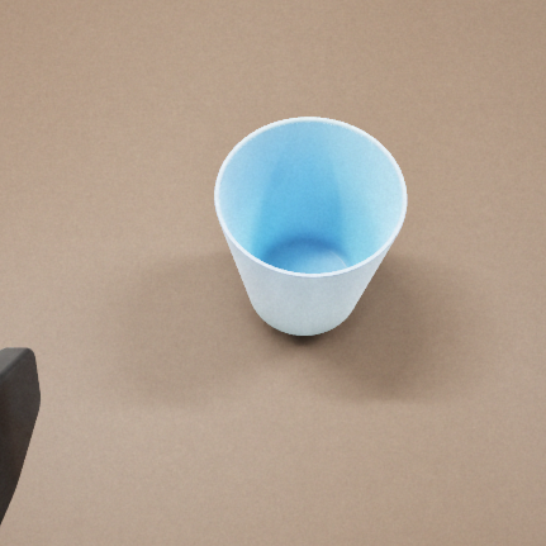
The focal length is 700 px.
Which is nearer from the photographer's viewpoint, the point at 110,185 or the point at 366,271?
the point at 366,271

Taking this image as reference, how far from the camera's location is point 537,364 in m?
0.335

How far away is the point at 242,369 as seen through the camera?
332 mm

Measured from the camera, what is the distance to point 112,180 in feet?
1.257

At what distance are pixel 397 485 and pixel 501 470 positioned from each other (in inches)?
1.85

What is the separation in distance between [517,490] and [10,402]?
266 millimetres

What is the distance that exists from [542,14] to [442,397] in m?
0.262

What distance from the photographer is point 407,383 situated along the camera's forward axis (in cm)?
33.0

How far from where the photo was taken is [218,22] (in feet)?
1.441

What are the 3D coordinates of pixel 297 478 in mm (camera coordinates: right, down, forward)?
(11, 90, 309)

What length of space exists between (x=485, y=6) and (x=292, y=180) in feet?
0.698

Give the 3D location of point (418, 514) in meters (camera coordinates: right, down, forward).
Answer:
(0.063, 0.104, 0.302)

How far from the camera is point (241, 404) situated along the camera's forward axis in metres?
0.324

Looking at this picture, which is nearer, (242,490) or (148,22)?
(242,490)

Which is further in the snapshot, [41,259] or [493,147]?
[493,147]

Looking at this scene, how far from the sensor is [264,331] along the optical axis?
34.1 centimetres

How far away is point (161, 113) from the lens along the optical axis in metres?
0.405

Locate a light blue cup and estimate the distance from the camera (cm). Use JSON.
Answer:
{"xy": [316, 234], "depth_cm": 35.7}
